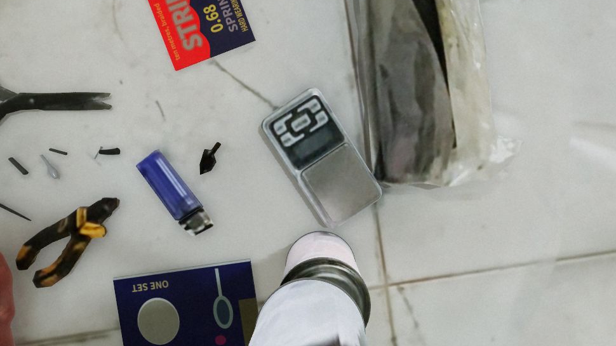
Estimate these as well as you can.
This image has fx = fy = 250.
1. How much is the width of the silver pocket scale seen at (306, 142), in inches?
~2.4 inches
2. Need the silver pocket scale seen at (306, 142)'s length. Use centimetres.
~11.7 centimetres
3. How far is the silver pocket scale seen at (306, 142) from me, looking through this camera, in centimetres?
~21.7 centimetres
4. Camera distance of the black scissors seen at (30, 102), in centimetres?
~22.7 centimetres
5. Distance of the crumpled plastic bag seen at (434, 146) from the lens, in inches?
~8.0 inches
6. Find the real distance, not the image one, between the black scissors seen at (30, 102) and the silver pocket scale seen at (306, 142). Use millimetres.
~258 millimetres
